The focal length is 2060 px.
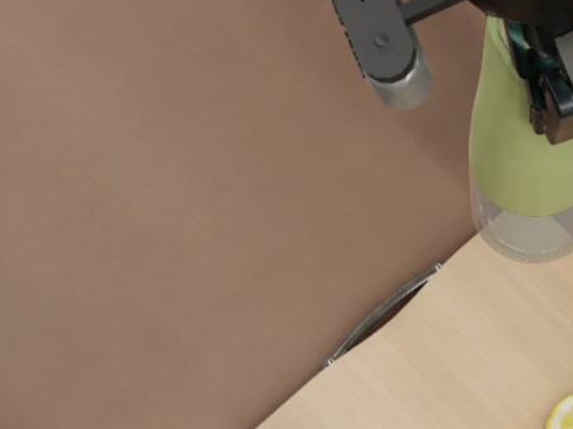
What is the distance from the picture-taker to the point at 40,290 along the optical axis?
4.384ft

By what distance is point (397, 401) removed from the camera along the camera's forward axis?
126.9cm

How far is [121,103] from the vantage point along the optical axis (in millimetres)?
1381

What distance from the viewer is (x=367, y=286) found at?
4.308ft

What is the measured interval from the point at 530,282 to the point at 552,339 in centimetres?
4.0

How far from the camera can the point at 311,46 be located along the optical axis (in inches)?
54.38

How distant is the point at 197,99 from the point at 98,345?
18.2cm

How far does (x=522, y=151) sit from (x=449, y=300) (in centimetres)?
24.8

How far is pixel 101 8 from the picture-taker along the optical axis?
141.0 centimetres

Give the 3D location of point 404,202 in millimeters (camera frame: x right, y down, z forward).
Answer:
(76, -8, 1332)

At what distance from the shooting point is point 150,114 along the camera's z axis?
137.5 centimetres

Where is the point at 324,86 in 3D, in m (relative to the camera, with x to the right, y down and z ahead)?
(0.025, -0.085, 1.369)

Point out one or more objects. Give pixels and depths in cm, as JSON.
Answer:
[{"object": "green bottle", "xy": [571, 229], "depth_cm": 115.9}]

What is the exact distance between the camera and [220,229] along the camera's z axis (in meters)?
1.339
